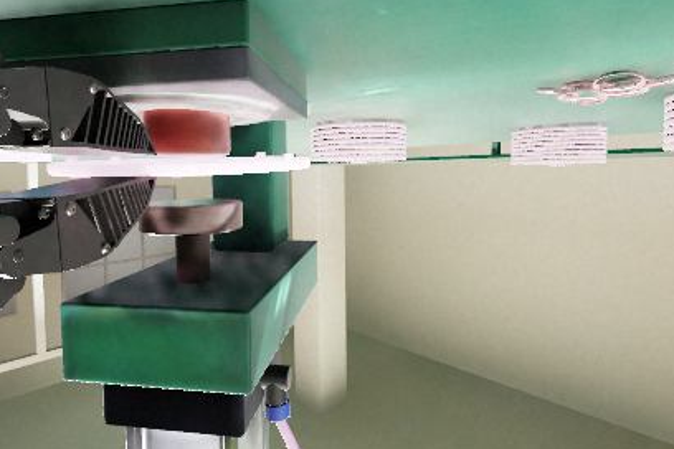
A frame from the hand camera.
Are my fingertips within 5.4 cm of the press machine at (207, 345)?
A) Yes
B) No
B
